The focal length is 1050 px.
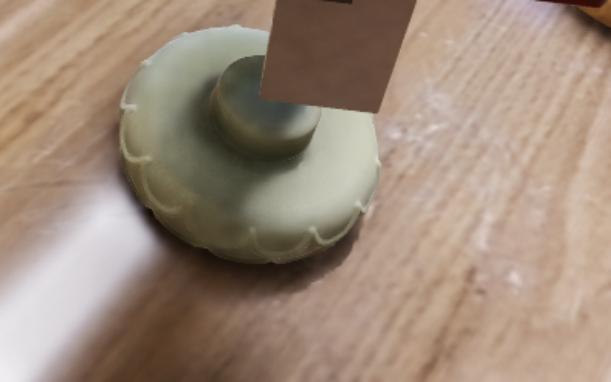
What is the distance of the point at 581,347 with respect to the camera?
27.1cm

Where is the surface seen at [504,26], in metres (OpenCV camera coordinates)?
(0.061, -0.051, 0.329)

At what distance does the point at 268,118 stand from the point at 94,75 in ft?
0.177

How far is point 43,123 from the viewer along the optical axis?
25.5 cm

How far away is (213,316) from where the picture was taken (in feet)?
0.793

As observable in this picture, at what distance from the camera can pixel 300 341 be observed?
24.6cm

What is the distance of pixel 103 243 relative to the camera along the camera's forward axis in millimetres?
242

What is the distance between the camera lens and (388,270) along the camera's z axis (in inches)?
10.42

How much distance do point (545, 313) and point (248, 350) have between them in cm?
8.0

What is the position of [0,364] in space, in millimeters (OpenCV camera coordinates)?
(-64, 36, 219)

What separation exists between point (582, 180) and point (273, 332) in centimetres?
10.9

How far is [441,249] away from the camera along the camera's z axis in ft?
0.898

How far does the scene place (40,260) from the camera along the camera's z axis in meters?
0.235

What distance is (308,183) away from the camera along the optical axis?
24.9 cm

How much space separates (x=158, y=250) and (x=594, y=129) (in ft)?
0.466

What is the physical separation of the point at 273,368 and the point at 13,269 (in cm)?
6.3

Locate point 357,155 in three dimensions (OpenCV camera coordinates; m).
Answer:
(0.013, -0.009, 0.259)
